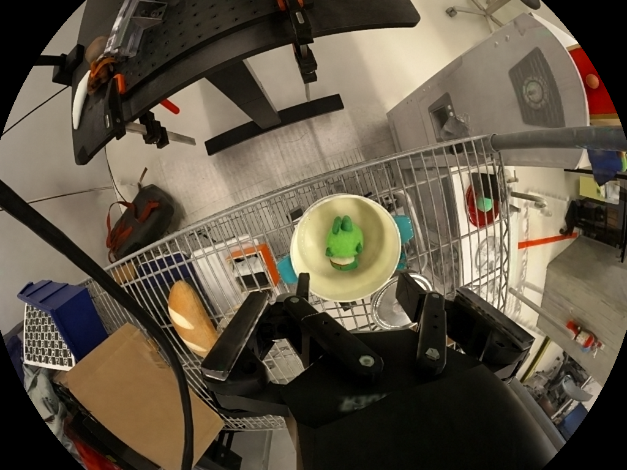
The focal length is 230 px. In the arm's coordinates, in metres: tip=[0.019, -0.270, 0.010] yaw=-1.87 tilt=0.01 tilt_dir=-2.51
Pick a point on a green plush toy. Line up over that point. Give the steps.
Green plush toy: at (349, 238)
Going straight down, the gripper lands at: (338, 244)
Offset right in the image ≈ 0.012 m
Offset up in the image ≈ 0.007 m
Image right, in the arm's axes = (cos(yaw), sin(yaw)) = (cos(-1.87), sin(-1.87)) = (-0.295, -0.956)
Image up, in the arm's axes = (-sin(yaw), cos(yaw)) = (0.956, -0.295)
Move = offset right · image right + offset up · image up = 0.012 · (-0.295, -0.956) + 0.007 · (0.956, -0.295) = (0.003, -0.014) m
New position = tip + move = (0.019, -0.270) + (0.003, -0.014) = (0.022, -0.284) m
Length of the move = √(0.003² + (-0.014)²) = 0.014 m
Lined up before moving (within 0.02 m)? 0.014 < 0.02, so yes
